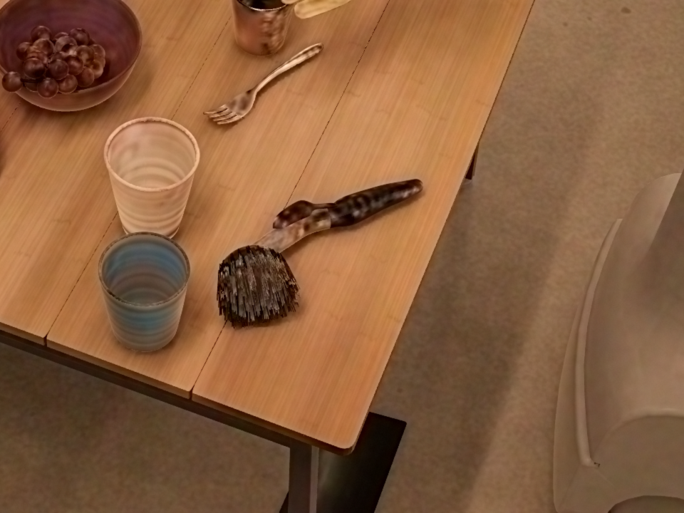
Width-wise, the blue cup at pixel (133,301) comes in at 0.08 metres.
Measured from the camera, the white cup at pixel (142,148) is 1.55 metres away.
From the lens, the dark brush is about 1.48 metres away.
